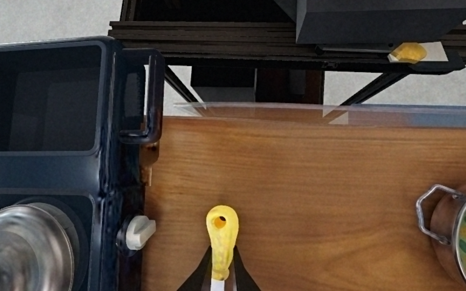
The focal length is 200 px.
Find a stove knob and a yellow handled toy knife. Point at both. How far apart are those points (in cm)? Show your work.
Stove knob: pixel (141, 234), depth ≈ 16.2 cm
Yellow handled toy knife: pixel (227, 238), depth ≈ 15.4 cm
Offset across the image ≈ 7.0 cm
Depth offset = 16.2 − 15.4 = 0.8 cm
Distance = √(offset across the image² + depth offset²) = √(7.0² + 0.8²) = 7.0 cm
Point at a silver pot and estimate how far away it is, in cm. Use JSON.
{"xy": [449, 216], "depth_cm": 14.8}
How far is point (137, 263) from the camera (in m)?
0.180
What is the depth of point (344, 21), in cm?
18.9
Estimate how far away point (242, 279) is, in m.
0.124
